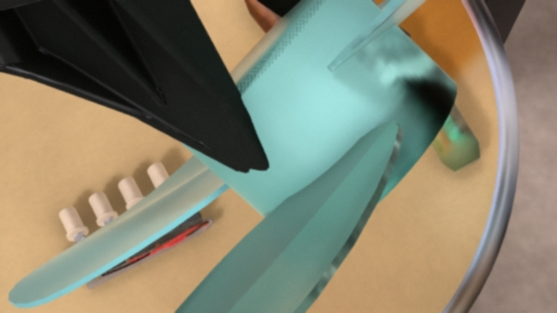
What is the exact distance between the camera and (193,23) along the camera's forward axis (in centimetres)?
27.1

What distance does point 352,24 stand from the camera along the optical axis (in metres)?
0.294

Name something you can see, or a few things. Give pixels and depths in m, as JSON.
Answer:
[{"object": "teal fan blade", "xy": [304, 82], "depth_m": 0.286}]

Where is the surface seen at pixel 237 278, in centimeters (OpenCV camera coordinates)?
(-1.1, 3.4, 28.3)

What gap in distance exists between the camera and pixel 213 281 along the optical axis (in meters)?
0.298

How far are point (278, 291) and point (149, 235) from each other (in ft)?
0.372

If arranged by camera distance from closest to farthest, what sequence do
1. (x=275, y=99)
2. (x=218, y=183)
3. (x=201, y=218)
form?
(x=275, y=99), (x=218, y=183), (x=201, y=218)

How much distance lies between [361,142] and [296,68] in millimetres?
28

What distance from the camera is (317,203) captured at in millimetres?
278

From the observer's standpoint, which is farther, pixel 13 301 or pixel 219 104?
pixel 13 301

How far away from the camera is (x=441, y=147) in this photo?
56.6cm

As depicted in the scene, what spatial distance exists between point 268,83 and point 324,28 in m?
0.023

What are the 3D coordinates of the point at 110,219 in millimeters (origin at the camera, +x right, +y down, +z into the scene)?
(-92, 35, 564)

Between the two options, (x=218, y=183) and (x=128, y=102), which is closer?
(x=128, y=102)

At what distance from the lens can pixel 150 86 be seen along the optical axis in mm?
289

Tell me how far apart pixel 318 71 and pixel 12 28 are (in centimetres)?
8.9

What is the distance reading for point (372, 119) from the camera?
29.1 centimetres

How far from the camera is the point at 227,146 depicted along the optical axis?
0.969ft
